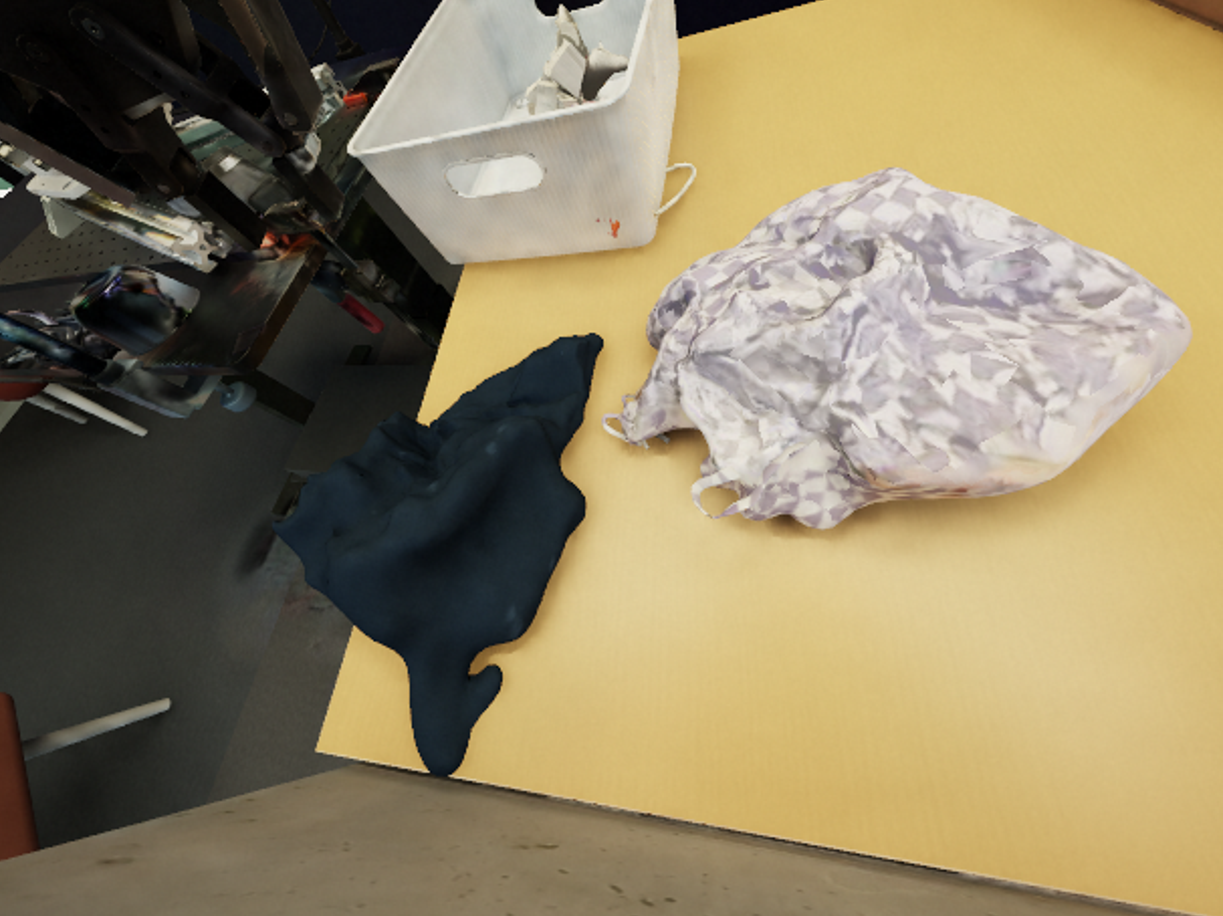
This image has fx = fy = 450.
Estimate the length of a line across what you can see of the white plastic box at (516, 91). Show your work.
True size ≈ 34.7 cm
Endpoints: (375, 104), (677, 78)
Apparent size = sqrt((677 - 375)^2 + (104 - 78)^2) = 303 px
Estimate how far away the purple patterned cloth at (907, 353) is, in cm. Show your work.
True size ≈ 21.6 cm
Endpoints: (829, 528), (978, 198)
Apparent size = sqrt((978 - 829)^2 + (528 - 198)^2) = 362 px
Depth = focal length * true size / apparent size = 450 * 21.6 / 362 = 26.9 cm
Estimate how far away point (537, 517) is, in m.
0.34
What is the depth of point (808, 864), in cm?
23.1
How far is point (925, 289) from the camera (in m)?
0.27
